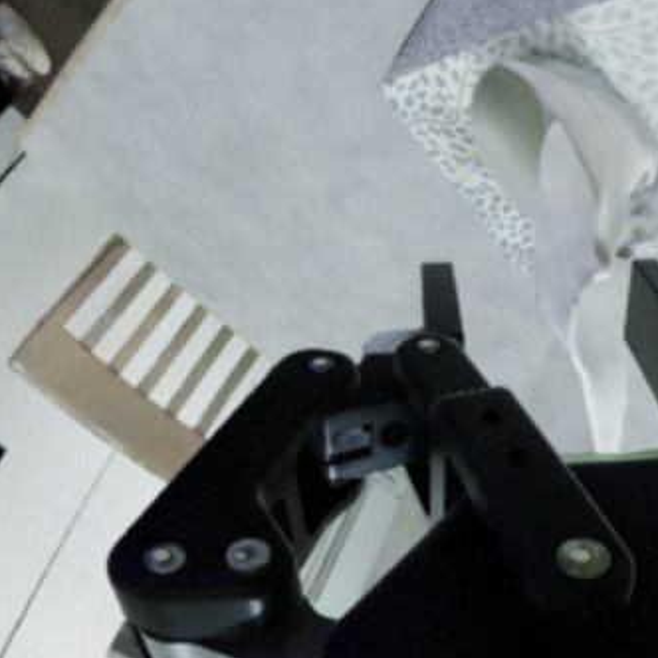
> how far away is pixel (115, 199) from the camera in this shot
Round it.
Somewhere near 70 cm.
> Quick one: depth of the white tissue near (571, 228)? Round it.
It's about 16 cm away.
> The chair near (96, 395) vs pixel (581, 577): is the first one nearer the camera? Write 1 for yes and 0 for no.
0
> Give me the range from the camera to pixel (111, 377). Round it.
I'd say 110 cm.
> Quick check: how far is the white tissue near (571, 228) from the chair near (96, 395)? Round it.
It's about 103 cm.
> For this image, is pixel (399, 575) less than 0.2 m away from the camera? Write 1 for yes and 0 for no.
1
